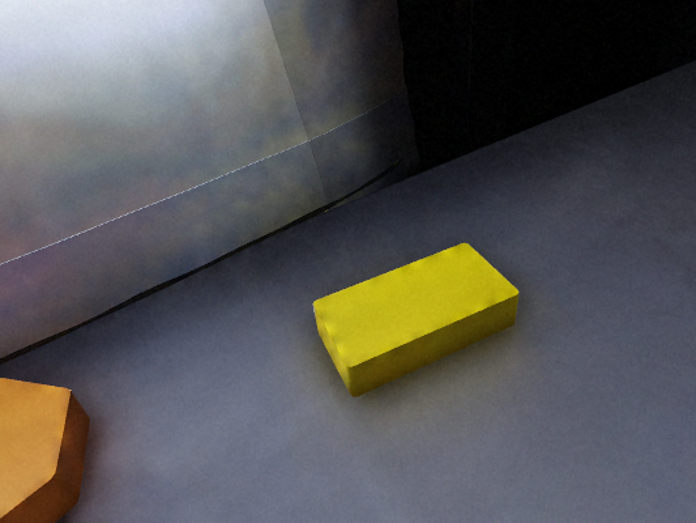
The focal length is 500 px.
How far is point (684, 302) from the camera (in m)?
0.164
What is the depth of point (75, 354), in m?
0.174
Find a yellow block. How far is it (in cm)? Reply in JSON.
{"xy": [452, 305], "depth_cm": 15.4}
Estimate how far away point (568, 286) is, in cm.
17.5
